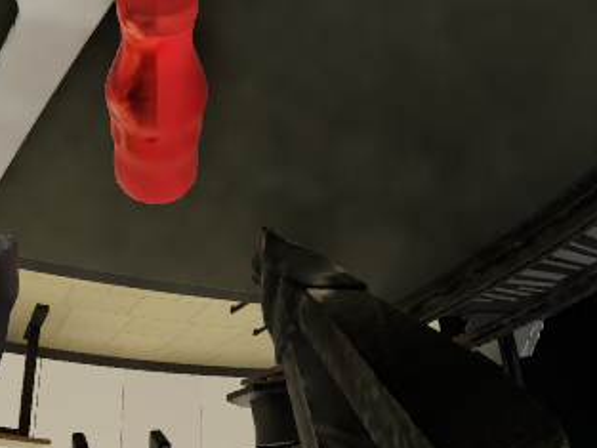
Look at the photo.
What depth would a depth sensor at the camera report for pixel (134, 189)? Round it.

6 inches

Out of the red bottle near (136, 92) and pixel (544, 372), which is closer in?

the red bottle near (136, 92)

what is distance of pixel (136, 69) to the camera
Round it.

5 inches

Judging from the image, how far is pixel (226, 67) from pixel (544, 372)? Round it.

19 inches

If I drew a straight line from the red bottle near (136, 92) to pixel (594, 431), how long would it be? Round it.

20 inches

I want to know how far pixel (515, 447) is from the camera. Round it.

2 inches

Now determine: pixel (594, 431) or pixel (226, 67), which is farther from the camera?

pixel (594, 431)

